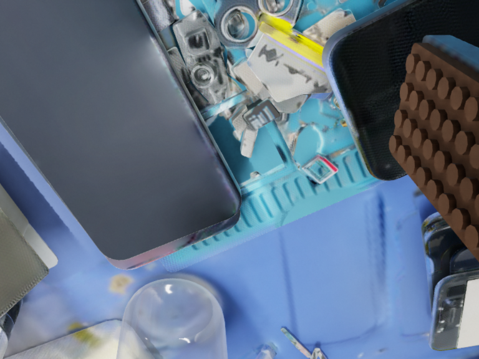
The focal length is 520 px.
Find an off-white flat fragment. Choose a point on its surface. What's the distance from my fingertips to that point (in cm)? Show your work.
Where the fingertips would meet: pixel (173, 76), depth ≈ 10.1 cm
Off-white flat fragment: pixel (274, 62), depth ≈ 21.7 cm
Forward = object depth - fingertip depth = 21.7 - 10.1 = 11.6 cm
Right of the fingertips ≈ 4.0 cm
Down from the fingertips ≈ -2.9 cm
Distance = √(forward² + right² + down²) = √(11.6² + 4.0² + (-2.9)²) = 12.6 cm
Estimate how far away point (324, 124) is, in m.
0.242
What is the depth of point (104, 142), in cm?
21.7
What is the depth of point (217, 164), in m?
0.221
